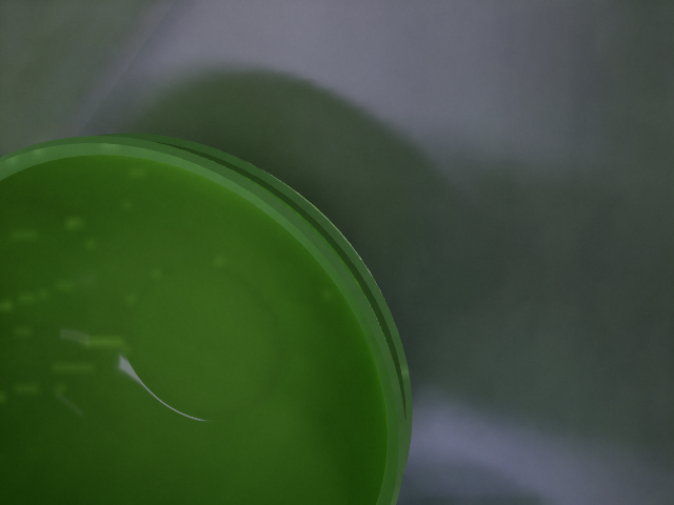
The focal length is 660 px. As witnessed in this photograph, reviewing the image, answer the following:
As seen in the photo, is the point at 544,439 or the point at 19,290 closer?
the point at 19,290

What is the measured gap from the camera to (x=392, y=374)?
12.6cm

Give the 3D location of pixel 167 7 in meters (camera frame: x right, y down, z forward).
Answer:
(-0.046, -0.066, 0.179)

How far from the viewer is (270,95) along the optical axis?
0.182 m

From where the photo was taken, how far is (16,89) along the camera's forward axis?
0.160 metres

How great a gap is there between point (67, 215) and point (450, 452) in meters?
0.127

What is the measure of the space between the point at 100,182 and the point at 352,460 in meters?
0.088

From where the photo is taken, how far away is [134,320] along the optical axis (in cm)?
18.4

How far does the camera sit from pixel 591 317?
17.9 cm

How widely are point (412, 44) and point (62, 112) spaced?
0.320 feet

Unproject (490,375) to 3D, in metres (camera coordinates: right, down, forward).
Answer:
(0.044, 0.035, 0.190)

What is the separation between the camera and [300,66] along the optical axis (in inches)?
7.03

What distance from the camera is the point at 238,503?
0.585 feet

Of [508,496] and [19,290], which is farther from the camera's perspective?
[508,496]

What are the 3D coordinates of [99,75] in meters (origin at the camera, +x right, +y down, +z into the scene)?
(-0.066, -0.049, 0.183)

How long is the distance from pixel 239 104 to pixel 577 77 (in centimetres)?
8.9

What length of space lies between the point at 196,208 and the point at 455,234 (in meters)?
0.070

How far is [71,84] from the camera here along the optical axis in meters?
0.177

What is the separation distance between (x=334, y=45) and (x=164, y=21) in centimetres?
4.7

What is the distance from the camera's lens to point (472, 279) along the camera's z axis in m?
0.184
